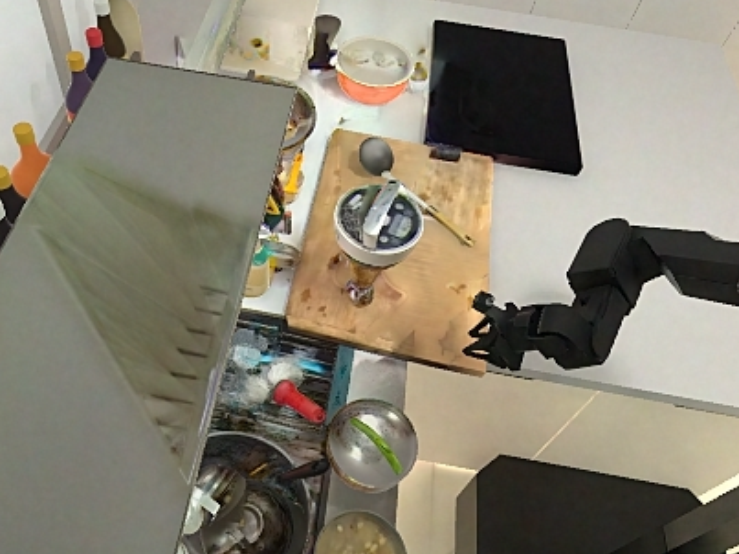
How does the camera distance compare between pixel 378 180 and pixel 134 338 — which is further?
pixel 378 180

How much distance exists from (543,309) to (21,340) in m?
0.783

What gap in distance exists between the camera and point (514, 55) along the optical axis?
1.913m

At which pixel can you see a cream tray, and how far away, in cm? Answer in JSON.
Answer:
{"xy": [257, 44], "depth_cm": 182.2}

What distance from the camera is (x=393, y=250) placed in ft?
3.853

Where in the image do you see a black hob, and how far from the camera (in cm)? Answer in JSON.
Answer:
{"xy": [512, 88], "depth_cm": 182.7}

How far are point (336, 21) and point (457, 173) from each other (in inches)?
26.00

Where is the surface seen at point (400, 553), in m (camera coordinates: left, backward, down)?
(-0.045, -1.110, 0.434)

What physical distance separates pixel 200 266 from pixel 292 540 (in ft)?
2.350

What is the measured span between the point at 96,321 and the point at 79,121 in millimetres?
337

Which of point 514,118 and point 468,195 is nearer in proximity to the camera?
point 468,195

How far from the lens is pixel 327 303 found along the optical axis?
4.493ft

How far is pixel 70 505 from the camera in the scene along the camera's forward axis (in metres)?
0.633

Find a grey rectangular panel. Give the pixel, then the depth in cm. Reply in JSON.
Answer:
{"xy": [41, 443], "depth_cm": 65.9}

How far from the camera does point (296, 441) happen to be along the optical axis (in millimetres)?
1434

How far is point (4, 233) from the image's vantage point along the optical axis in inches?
35.69

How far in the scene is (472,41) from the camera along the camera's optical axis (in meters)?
1.927

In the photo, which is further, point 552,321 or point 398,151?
point 398,151

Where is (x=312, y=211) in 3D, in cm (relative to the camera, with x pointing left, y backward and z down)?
(13.1, -149.9, -15.0)

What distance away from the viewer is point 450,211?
5.120 feet
